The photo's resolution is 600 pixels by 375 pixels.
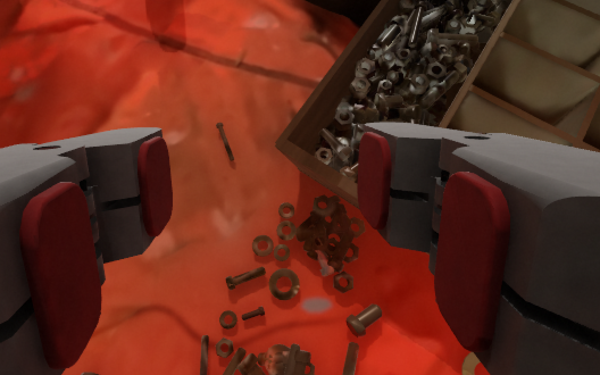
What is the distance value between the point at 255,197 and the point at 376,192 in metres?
0.12

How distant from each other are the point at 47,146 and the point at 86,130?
0.583ft

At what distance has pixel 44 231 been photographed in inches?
2.12

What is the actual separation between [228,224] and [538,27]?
0.24m

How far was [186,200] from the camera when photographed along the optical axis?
0.753ft

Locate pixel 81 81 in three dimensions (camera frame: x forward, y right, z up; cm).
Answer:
(25.3, -15.6, 7.6)

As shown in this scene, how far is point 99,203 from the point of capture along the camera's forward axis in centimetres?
9.9

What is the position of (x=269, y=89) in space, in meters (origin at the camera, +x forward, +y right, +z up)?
(0.261, -0.022, 0.070)

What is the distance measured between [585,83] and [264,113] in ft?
0.63

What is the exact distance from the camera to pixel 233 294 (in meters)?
0.21

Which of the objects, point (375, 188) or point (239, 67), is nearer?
point (375, 188)

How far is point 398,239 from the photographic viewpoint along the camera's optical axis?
115 millimetres

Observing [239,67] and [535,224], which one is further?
[239,67]

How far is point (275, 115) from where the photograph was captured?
254mm

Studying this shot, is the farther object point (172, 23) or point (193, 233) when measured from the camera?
point (172, 23)

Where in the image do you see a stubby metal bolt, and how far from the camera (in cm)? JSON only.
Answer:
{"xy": [351, 321], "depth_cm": 20.0}

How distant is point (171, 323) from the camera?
0.672ft

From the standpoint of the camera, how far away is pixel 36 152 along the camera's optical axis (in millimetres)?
78
